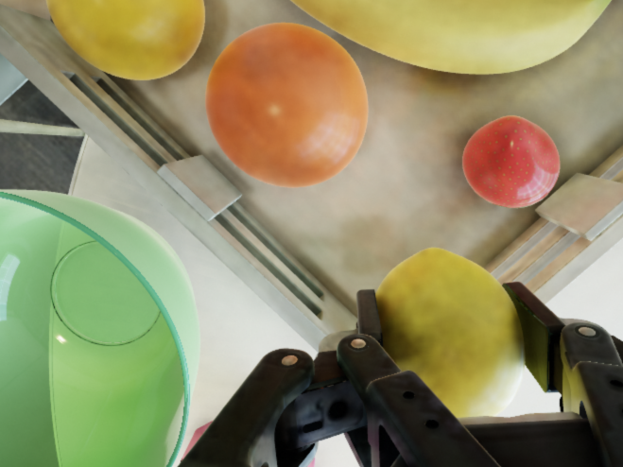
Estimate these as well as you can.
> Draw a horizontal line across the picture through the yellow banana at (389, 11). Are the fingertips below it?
Yes.
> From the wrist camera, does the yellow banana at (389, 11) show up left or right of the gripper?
Should be left.
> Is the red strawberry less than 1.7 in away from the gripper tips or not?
no
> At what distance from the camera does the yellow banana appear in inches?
About 7 in.
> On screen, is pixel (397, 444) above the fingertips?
No.
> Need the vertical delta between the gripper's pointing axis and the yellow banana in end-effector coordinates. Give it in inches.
Jog 5 in up.
